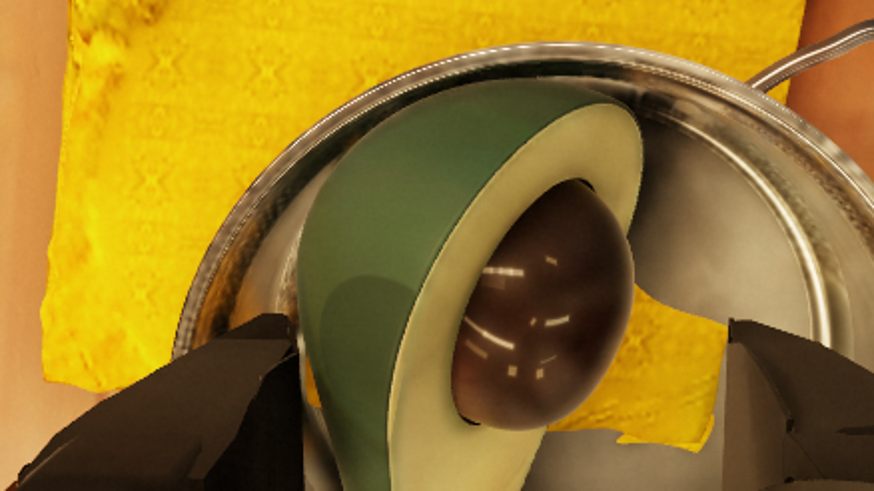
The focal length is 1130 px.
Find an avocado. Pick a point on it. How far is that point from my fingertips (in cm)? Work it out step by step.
Where the fingertips would meet: at (514, 412), depth ≈ 14.3 cm
Avocado: at (475, 222), depth ≈ 11.8 cm
Ahead = object depth − fingertip depth = 11.8 − 14.3 = -2.5 cm
Right of the fingertips ≈ -0.4 cm
Down from the fingertips ≈ -2.4 cm
Total distance = √(ahead² + right² + down²) = √((-2.5)² + (-0.4)² + (-2.4)²) = 3.5 cm
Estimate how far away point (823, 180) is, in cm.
13.6
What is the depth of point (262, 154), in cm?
16.5
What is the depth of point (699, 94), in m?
0.13
